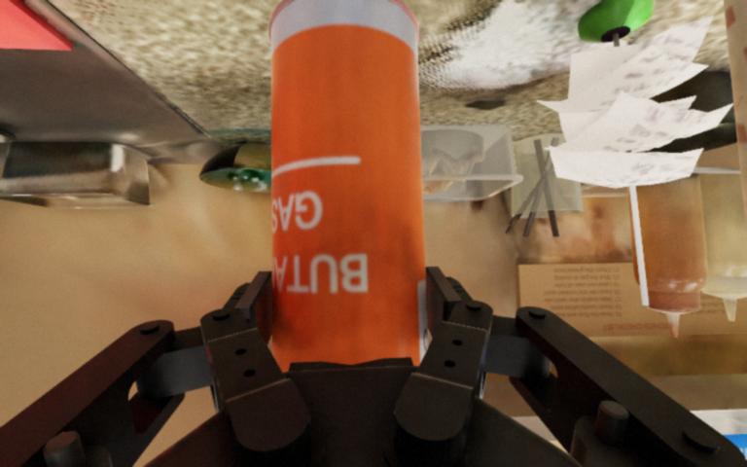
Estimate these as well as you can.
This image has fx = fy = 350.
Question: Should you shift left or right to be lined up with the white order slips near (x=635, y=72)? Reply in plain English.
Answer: Relative to my fingers, the white order slips near (x=635, y=72) is on my right.

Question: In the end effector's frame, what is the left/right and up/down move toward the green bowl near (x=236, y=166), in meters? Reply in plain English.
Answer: The alignment correction needed for the green bowl near (x=236, y=166) in the end effector's frame is 0.130 meters to the left and 0.033 meters up.

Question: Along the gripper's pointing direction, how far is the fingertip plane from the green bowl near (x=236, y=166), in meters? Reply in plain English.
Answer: Along the gripper's pointing direction, the green bowl near (x=236, y=166) lies ahead of the fingertips by 0.282 meters.

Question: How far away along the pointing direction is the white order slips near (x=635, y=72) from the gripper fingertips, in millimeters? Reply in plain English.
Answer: Measured along the approach axis, the fingertips are short of the white order slips near (x=635, y=72) by 58 millimeters.

